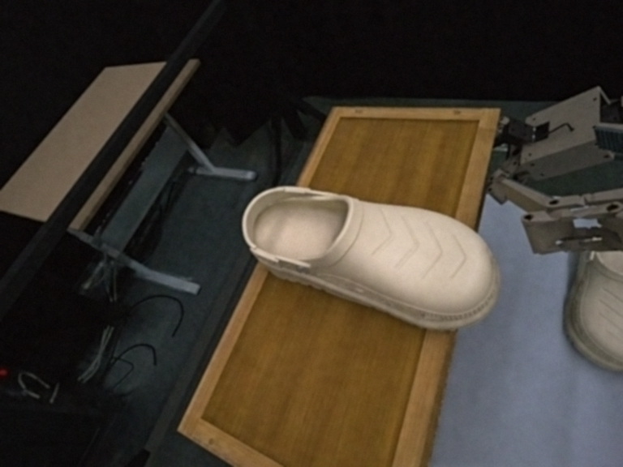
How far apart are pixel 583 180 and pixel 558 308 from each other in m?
1.033

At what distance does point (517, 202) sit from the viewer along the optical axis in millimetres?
281

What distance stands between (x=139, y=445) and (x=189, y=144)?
1.431 metres

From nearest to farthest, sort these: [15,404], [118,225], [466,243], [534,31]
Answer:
[466,243] < [15,404] < [534,31] < [118,225]

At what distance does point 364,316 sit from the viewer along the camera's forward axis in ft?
1.151

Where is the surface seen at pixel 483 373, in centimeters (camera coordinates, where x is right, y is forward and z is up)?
(30.5, 61.3, -24.9)

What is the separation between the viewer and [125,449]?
56.17 inches

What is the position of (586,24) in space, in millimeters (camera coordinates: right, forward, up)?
(1019, 1277, 773)

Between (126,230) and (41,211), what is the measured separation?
47.3 cm

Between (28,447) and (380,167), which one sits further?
(28,447)

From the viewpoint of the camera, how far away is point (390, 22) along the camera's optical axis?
156.7cm

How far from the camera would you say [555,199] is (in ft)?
0.765

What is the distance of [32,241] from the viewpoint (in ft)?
3.075

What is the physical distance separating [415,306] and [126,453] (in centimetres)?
163.8

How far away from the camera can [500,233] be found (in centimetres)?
72.7

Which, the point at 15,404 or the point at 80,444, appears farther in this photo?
the point at 80,444

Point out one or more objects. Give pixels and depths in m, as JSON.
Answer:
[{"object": "beige clog", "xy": [441, 257], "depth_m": 0.288}]

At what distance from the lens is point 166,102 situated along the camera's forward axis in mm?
1284
